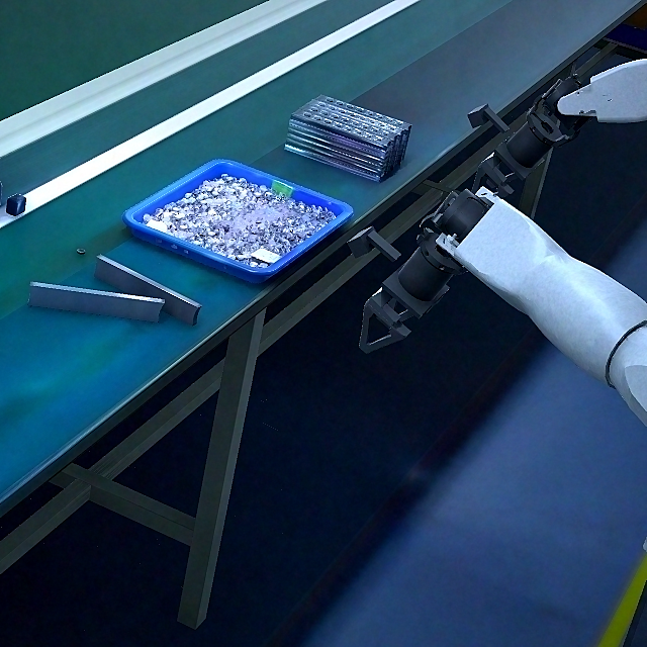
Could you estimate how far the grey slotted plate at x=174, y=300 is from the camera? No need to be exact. About 2.3 meters from the camera.
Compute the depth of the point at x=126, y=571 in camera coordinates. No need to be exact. About 3.1 meters.
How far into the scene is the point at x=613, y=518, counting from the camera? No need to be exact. 3.5 meters or so.
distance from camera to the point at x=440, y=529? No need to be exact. About 3.4 meters.
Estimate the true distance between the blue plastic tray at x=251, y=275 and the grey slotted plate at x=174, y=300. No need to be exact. About 0.2 meters.
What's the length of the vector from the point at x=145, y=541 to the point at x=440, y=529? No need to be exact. approx 0.6 meters
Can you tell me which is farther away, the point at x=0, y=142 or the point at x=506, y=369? The point at x=506, y=369 is deeper.
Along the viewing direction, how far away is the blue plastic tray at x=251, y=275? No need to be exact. It's 2.5 meters away.
